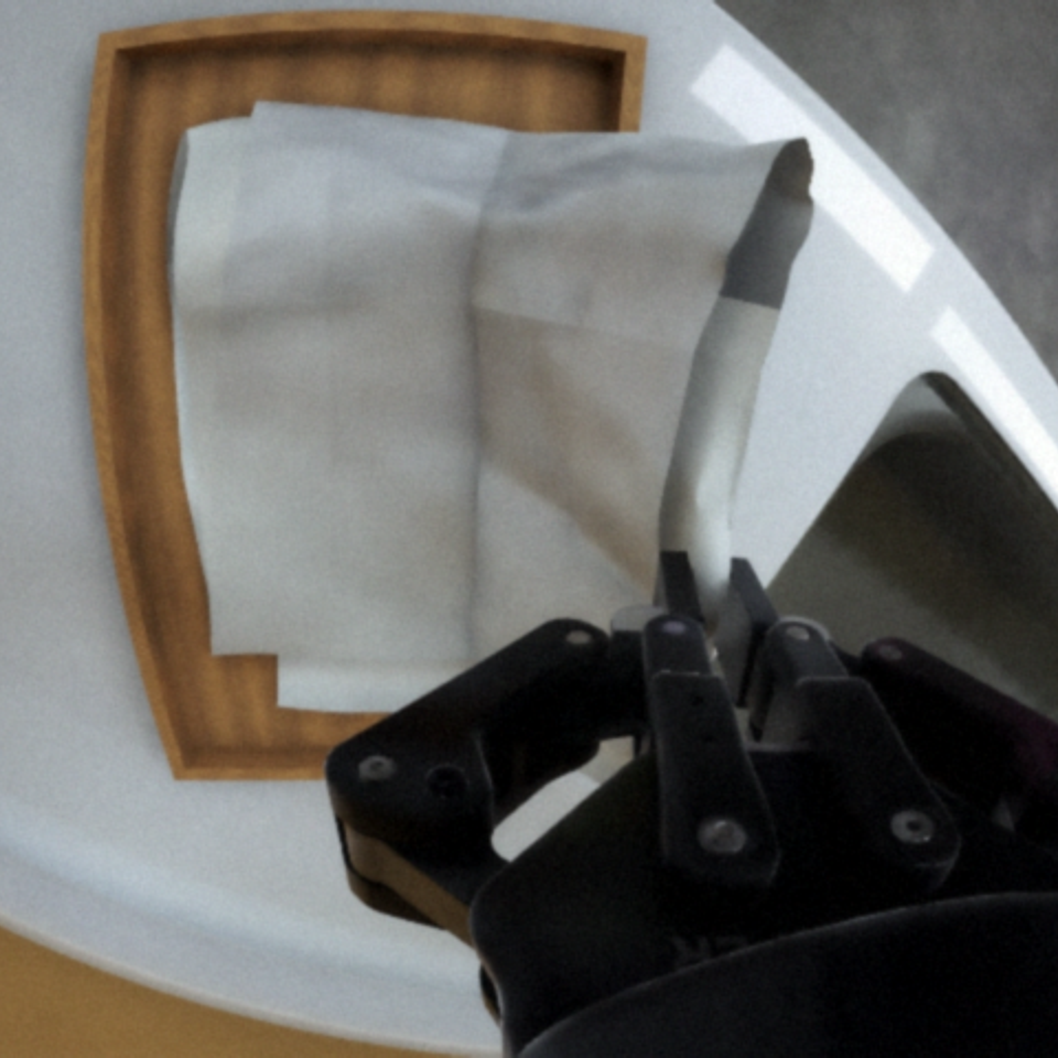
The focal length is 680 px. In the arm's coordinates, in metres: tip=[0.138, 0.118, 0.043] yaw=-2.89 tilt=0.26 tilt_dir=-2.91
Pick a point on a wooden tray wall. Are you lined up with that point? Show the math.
Wooden tray wall: at (95, 305)
Where the gripper would land: (578, 449)
Gap right in the image ≈ -0.195 m
Gap up in the image ≈ 0.067 m
Image right, in the arm's axes = (cos(yaw), sin(yaw)) = (cos(-2.89), sin(-2.89)) = (-0.969, -0.249)
Image up, in the arm's axes = (-sin(yaw), cos(yaw)) = (0.249, -0.969)
Move = gap right · image right + gap up · image up = -0.195 · (-0.969, -0.249) + 0.067 · (0.249, -0.969) = (0.206, -0.016) m
Target = tip + move = (0.138, 0.118) + (0.206, -0.016) = (0.344, 0.102) m
Length of the move = √(0.206² + (-0.016)²) = 0.207 m
Lined up (within 0.02 m)? 0.207 ≥ 0.02, so no
